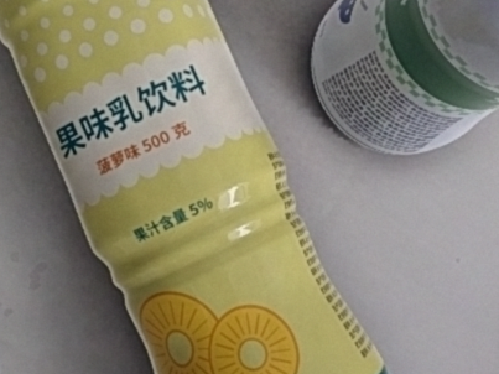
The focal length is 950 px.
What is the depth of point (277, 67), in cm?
33.9
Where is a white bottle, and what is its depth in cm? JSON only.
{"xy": [403, 39], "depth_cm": 27.1}
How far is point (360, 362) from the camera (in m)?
0.263
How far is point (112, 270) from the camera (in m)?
0.269
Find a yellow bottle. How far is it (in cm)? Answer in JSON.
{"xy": [238, 281], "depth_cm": 25.5}
